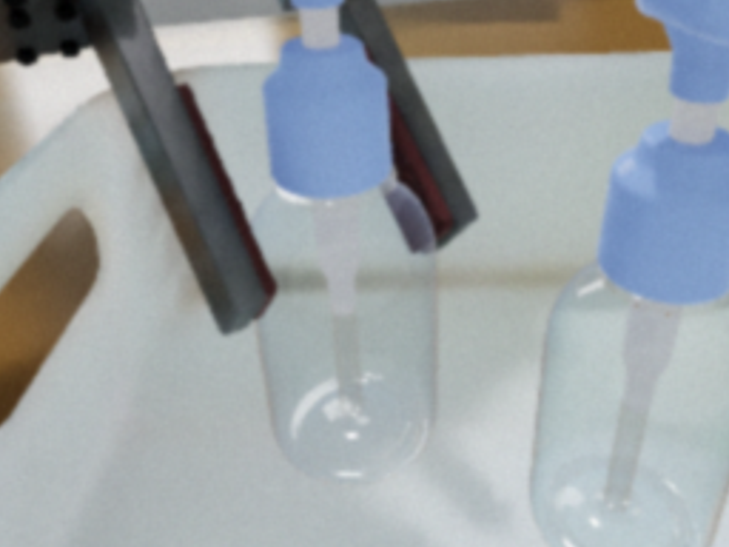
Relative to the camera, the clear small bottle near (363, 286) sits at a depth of 11.2 centimeters.
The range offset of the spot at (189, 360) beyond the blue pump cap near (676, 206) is 9.9 centimeters.
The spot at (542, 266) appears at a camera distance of 20.6 centimeters.
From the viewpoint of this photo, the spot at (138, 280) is 18.3 centimeters away.
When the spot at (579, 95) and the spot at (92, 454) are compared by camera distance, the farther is the spot at (579, 95).
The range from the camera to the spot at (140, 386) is 17.9 centimeters.
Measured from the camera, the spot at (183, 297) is 20.4 centimeters away.
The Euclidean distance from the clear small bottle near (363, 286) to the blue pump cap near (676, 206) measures 4.8 centimeters.
